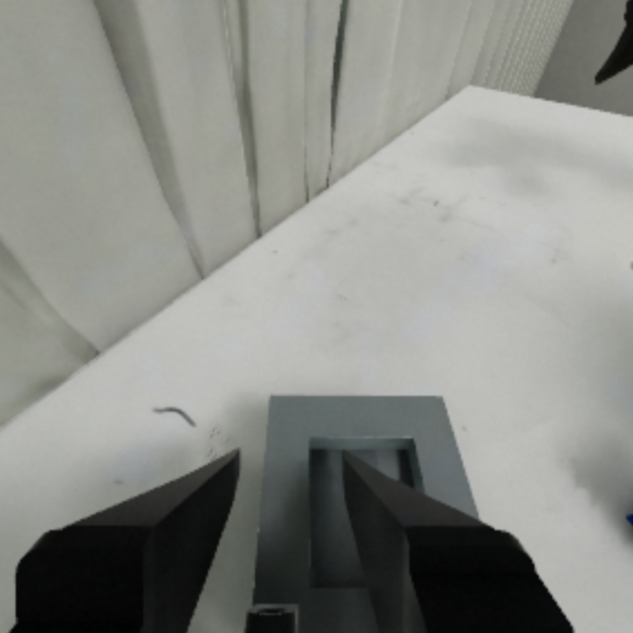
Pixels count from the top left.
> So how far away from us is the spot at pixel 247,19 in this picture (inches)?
9 in
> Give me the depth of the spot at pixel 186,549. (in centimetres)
12 cm
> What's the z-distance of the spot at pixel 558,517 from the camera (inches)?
10 in
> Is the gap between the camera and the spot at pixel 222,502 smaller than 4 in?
no
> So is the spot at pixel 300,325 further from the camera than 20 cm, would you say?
yes
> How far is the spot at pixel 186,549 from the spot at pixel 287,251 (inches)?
12 in
